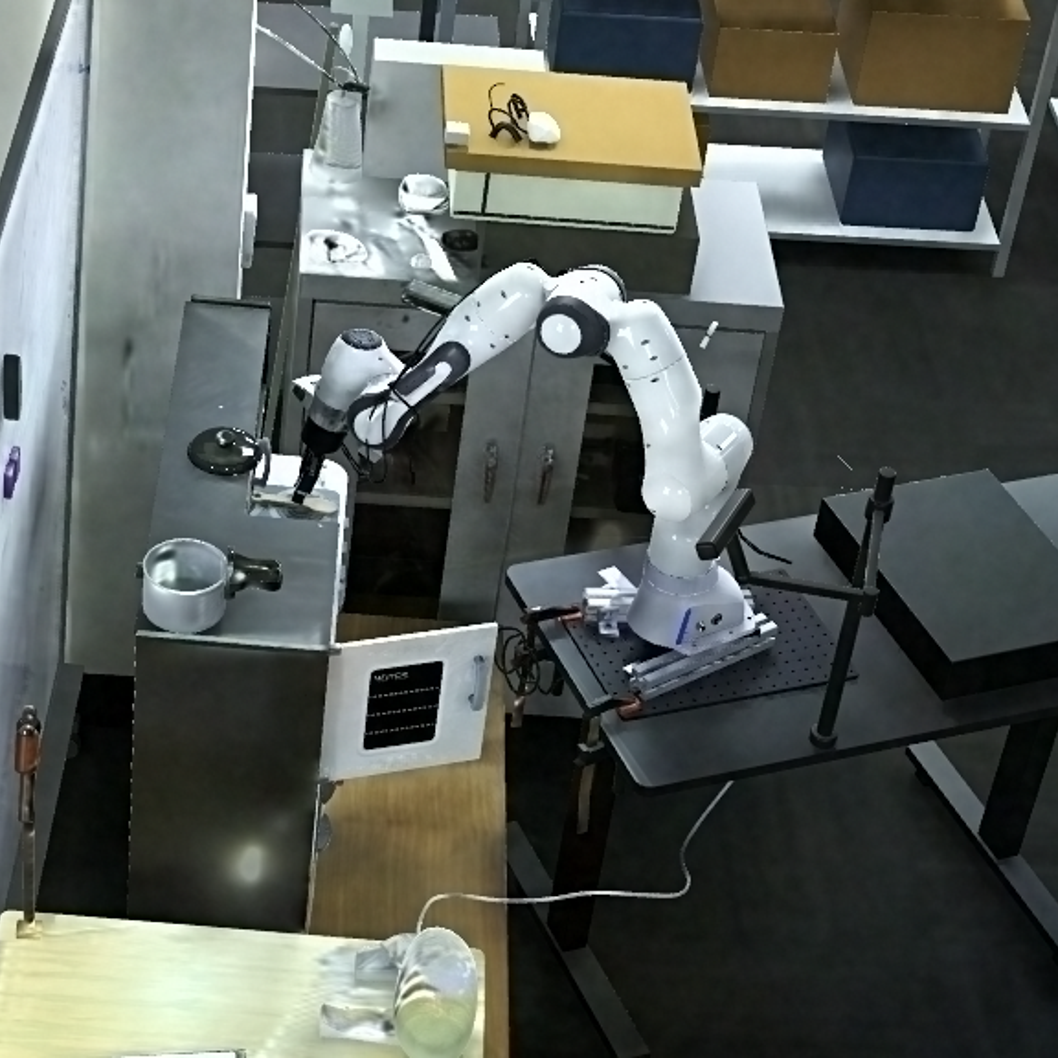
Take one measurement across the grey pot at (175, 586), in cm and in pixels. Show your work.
True span ≈ 20.6 cm
Edges: (143, 594), (280, 566)
Span in pixels = √((280 - 143)² + (594 - 566)²) = 140 px
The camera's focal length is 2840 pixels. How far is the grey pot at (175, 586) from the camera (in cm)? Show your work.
Distance = focal length × true span / span in pixels = 2840 × 20.6 / 140 = 417.9 cm
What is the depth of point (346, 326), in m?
5.369
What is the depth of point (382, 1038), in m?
4.313
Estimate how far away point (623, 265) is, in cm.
531.4
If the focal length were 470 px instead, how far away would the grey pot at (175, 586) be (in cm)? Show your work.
Distance = focal length × true span / span in pixels = 470 × 20.6 / 140 = 69.2 cm
